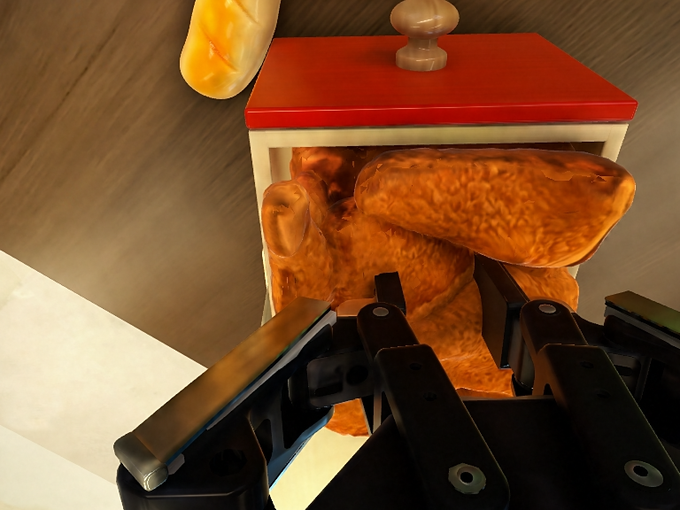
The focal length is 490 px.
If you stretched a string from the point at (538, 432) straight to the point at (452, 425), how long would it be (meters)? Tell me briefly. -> Best guess: 0.019 m.
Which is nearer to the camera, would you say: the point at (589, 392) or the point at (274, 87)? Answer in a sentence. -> I'd say the point at (589, 392).
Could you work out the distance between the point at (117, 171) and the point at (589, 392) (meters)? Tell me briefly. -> approx 0.246 m
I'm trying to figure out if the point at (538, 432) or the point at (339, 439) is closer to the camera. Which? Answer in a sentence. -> That's the point at (538, 432).
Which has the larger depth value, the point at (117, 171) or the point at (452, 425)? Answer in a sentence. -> The point at (117, 171) is farther.
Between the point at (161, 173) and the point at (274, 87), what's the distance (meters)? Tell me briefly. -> 0.128 m
